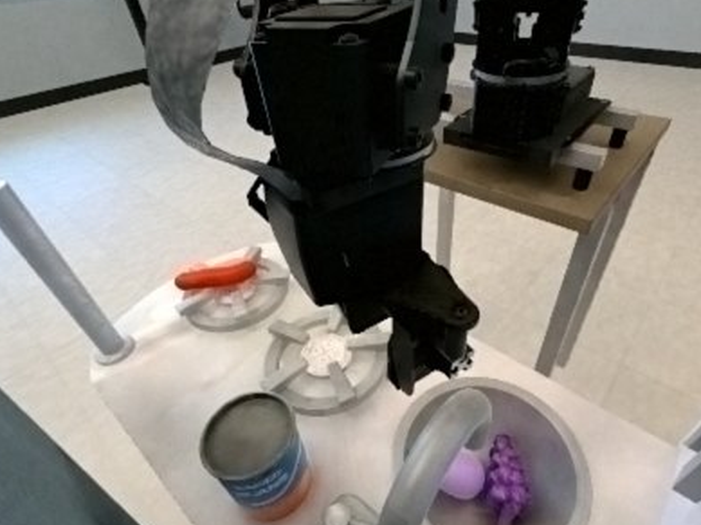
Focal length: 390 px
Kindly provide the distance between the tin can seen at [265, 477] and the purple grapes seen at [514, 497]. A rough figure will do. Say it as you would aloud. Twenty centimetres.
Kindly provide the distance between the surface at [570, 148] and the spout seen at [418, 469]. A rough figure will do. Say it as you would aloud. Thirty-nine centimetres.
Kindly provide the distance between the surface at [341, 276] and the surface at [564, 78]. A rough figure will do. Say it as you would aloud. Thirty-nine centimetres.
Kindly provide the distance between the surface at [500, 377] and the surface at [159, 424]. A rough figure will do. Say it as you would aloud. Thirty-three centimetres.
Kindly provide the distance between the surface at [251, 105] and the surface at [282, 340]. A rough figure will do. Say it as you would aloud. Thirty-six centimetres.
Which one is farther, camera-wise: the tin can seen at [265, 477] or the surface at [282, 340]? The surface at [282, 340].
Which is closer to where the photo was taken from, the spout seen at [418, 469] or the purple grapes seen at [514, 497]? The spout.
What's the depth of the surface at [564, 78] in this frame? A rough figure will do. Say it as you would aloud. Thirty-eight centimetres.
